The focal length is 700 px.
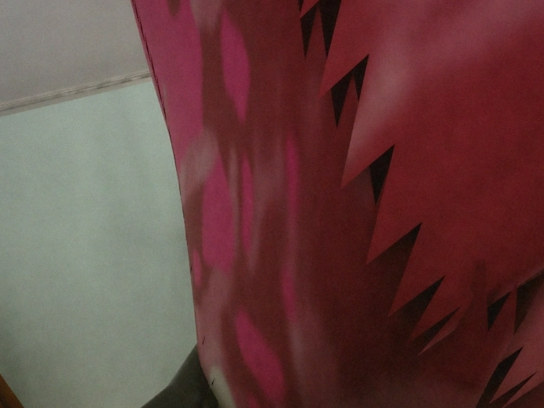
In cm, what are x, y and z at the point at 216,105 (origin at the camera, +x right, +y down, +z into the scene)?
(-0.7, -1.2, 8.2)

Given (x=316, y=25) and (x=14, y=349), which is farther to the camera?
(x=14, y=349)

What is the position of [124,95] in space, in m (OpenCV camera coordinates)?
(-0.140, -0.103, 0.657)

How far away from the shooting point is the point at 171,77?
10.9 centimetres

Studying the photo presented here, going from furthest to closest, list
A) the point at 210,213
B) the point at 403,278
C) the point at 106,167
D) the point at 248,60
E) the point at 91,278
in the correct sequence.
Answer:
1. the point at 106,167
2. the point at 91,278
3. the point at 210,213
4. the point at 248,60
5. the point at 403,278

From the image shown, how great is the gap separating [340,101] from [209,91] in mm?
23

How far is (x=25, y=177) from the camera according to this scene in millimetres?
582

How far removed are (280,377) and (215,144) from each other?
29 mm

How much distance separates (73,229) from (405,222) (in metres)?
0.51

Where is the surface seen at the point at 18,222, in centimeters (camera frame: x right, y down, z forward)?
(-19.8, 1.4, 54.2)

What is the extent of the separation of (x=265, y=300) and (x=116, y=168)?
52.4 centimetres

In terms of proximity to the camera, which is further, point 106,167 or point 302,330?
point 106,167

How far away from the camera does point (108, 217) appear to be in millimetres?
538

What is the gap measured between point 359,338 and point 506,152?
20 millimetres

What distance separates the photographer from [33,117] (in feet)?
2.12

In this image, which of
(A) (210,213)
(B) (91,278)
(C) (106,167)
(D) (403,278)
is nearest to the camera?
(D) (403,278)

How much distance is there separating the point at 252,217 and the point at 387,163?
0.058 ft

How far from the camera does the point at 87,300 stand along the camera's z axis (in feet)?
1.57

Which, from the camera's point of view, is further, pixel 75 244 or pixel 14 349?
pixel 75 244

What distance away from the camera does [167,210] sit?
0.54 metres

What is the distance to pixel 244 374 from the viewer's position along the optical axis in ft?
0.28

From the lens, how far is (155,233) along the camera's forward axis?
1.707ft

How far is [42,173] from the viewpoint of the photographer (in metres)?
0.58
